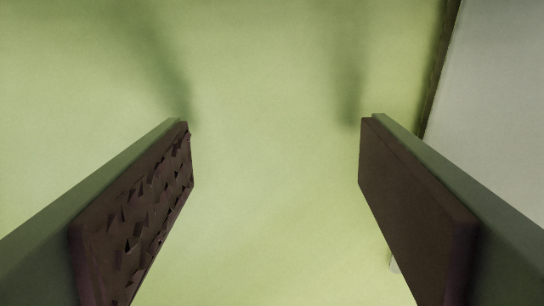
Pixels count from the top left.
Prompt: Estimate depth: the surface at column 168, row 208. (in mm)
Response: 78mm

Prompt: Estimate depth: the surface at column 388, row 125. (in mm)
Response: 83mm

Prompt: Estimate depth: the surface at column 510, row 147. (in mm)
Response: 110mm

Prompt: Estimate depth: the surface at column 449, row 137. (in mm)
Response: 108mm

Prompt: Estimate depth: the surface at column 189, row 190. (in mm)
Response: 97mm

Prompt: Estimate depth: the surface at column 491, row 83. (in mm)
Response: 96mm

